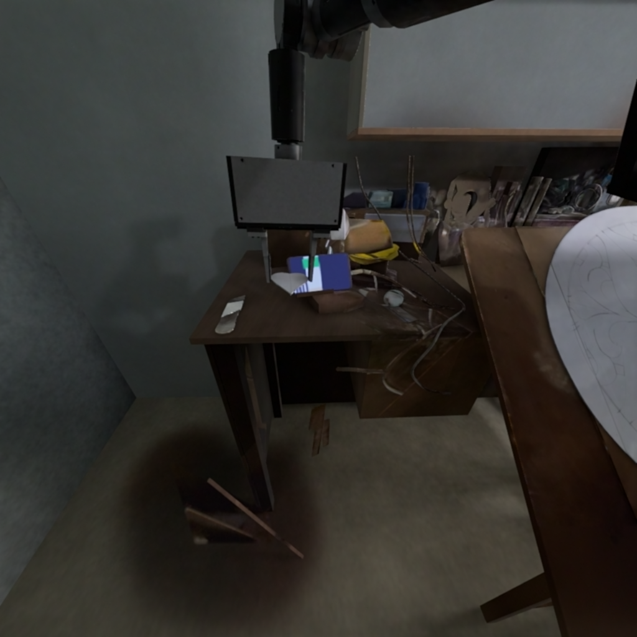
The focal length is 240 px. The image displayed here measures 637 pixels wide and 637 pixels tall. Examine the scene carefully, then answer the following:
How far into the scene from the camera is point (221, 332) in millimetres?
428

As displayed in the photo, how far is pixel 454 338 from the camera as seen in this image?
45.1 cm

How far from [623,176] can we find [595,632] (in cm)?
51.4

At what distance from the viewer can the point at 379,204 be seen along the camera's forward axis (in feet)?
2.238

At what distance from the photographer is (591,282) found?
0.456 m

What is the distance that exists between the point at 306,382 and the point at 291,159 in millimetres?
998

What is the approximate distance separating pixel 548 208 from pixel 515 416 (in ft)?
2.388

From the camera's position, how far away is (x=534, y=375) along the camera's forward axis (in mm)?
396

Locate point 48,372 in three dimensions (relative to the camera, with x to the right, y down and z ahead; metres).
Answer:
(-0.978, 0.197, 0.878)

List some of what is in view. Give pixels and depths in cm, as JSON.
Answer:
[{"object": "brown wooden block", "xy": [335, 301], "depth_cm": 48.4}, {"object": "flat blade", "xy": [234, 306], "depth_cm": 50.2}, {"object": "thin cable", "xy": [411, 203], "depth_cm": 46.1}, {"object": "brown rectangular sheet", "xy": [547, 238], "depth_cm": 48.9}, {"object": "drawing board", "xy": [563, 438], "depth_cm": 36.6}]

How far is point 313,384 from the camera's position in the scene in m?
1.172

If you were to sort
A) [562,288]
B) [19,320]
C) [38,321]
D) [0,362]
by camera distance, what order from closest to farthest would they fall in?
[562,288], [0,362], [19,320], [38,321]

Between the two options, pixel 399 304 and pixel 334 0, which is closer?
pixel 334 0

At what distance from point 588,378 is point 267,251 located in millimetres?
555

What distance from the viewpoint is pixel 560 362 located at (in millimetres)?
406

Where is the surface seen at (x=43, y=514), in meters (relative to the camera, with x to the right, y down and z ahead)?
(-0.952, 0.680, 0.841)

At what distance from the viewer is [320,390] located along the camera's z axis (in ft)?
3.930

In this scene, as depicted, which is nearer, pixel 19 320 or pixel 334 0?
pixel 334 0
